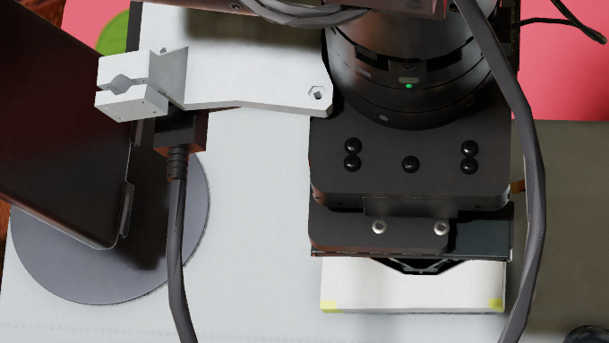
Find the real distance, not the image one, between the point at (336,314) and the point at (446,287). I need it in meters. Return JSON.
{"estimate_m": 0.046}
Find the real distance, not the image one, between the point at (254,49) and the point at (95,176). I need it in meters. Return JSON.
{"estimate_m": 0.167}
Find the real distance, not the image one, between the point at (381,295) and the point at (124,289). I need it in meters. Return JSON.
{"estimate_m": 0.105}
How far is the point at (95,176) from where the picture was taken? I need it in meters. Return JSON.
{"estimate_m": 1.103}
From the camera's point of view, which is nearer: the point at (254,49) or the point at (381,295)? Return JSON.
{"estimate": "point at (254,49)"}
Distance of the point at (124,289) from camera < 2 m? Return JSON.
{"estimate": true}
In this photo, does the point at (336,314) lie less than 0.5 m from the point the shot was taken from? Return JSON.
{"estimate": false}
